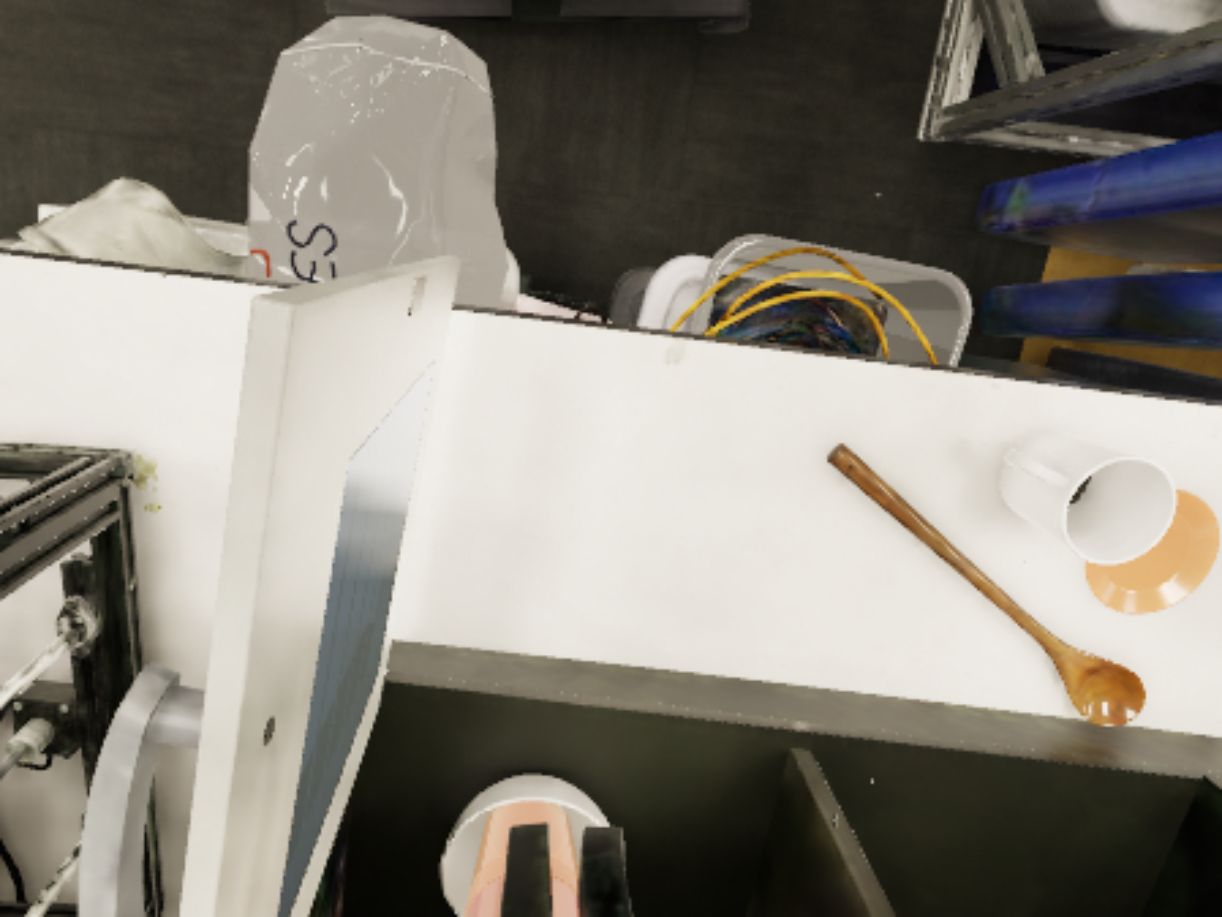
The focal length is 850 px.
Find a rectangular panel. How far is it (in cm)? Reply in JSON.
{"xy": [357, 398], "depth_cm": 23.2}
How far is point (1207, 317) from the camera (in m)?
0.910
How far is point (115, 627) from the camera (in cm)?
58.1
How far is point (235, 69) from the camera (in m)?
1.285
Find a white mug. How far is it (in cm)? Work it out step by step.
Pixel: (1125, 531)
Edge pixels: (1070, 549), (1102, 446)
Apparent size = √((1102 - 1070)² + (549 - 446)²) = 108 px
True size ≈ 6.8 cm
Depth = focal length × true size / apparent size = 850 × 6.8 / 108 = 53.5 cm
